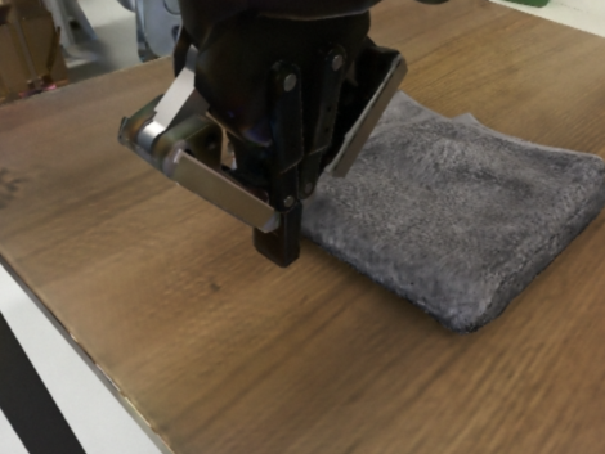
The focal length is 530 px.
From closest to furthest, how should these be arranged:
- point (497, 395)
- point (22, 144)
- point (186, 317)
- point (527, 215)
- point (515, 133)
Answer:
point (497, 395), point (186, 317), point (527, 215), point (22, 144), point (515, 133)

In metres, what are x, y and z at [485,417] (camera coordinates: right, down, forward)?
(0.080, 0.083, 0.230)

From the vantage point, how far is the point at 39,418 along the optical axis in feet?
1.29

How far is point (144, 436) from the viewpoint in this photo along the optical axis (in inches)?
37.25

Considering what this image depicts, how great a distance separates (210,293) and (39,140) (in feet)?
0.63

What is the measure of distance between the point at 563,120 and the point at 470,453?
12.75 inches

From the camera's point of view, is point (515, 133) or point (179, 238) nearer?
point (179, 238)

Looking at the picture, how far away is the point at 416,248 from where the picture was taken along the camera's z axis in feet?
0.90

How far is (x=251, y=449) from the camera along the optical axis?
214mm

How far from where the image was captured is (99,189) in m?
0.33

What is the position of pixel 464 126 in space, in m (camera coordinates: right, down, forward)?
(0.117, -0.073, 0.382)

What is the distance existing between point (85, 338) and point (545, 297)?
0.24 meters

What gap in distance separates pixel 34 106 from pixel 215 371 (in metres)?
0.28

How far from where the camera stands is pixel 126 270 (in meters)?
0.28

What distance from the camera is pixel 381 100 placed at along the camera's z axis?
23.0cm

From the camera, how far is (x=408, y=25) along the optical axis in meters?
0.58

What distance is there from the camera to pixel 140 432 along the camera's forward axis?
951 millimetres

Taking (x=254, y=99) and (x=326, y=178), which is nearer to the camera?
(x=254, y=99)

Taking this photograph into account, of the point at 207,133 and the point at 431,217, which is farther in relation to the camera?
the point at 431,217

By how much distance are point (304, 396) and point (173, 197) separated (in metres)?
0.16

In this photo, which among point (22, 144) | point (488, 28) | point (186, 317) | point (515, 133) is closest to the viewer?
point (186, 317)

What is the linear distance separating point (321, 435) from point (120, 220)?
173mm

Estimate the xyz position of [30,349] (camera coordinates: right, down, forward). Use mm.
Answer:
(-542, 244, 1068)
